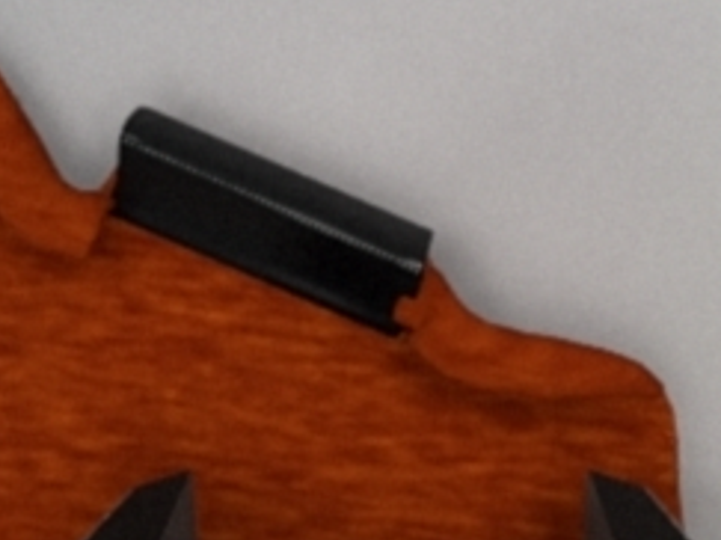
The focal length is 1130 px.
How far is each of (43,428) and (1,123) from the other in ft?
0.151

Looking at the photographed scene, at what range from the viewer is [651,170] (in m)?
0.173

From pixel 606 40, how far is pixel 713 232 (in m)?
0.034

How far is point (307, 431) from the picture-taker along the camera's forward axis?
0.170 meters

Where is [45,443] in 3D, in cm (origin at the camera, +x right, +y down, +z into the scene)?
(-4.7, 2.6, 17.2)

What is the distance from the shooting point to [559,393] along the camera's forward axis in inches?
6.31

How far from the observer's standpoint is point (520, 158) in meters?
0.174

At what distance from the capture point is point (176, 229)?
170 millimetres

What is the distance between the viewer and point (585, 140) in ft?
0.570

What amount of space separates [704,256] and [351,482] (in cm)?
6.4

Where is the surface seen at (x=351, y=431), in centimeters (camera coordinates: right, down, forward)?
(-0.1, 2.4, 17.0)

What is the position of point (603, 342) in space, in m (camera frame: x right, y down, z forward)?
(0.037, 0.011, 0.172)

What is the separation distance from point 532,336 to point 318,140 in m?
0.045

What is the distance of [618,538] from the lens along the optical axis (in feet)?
0.455

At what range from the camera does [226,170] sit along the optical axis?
16.4 centimetres

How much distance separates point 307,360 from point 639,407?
0.051 m

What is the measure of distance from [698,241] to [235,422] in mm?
76

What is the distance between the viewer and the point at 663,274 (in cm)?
17.2
